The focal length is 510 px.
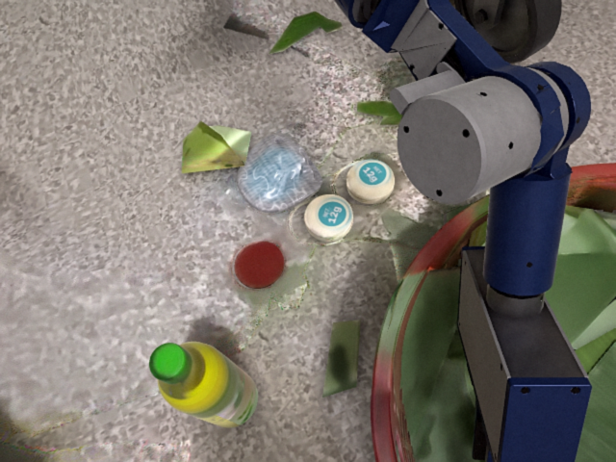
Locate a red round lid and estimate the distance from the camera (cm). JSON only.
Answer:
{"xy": [254, 262], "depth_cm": 73.2}

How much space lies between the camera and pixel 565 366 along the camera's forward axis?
11.56 inches

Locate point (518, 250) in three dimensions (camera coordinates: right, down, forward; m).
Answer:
(0.127, 0.012, 0.308)

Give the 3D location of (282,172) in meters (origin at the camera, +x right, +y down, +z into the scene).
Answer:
(-0.038, -0.088, 0.771)

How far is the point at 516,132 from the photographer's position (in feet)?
0.767

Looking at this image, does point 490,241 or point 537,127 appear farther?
point 490,241

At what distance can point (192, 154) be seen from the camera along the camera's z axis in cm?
81.1

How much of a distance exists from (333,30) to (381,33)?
66.7 cm

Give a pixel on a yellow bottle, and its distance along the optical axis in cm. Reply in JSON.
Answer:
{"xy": [216, 395], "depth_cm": 50.1}

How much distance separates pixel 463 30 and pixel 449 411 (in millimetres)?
381

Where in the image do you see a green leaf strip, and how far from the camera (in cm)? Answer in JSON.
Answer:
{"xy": [340, 372], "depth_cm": 64.9}

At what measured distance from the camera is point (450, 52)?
28.1cm

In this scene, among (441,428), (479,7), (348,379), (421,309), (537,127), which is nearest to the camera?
(537,127)

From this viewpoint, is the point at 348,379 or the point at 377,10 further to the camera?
the point at 348,379

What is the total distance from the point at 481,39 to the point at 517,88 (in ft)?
0.130

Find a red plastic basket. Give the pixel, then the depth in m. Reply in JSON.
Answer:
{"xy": [436, 253], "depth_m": 0.470}

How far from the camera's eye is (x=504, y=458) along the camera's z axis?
313 millimetres

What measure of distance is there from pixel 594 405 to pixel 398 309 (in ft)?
0.650

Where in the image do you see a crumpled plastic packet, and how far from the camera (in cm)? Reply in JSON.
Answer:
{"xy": [262, 182], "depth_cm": 77.8}

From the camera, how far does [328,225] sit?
2.360 ft

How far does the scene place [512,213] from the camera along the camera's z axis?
299 mm

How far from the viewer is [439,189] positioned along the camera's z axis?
0.250 metres

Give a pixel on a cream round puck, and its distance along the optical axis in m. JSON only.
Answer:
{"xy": [376, 173], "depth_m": 0.750}
